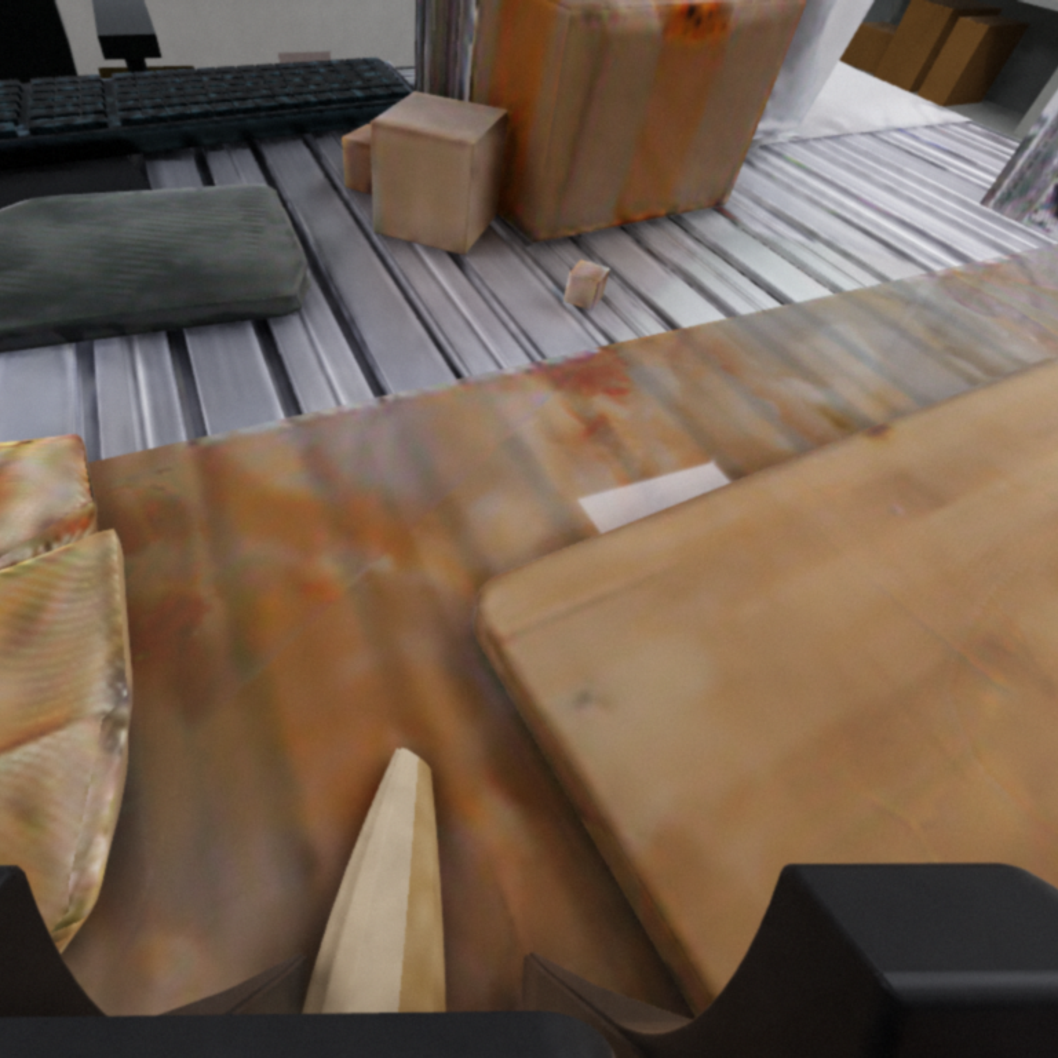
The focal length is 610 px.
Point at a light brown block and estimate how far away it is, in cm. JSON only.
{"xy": [429, 148], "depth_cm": 31.7}
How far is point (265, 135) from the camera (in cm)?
43.8
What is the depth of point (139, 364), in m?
0.27
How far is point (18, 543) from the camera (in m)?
0.17
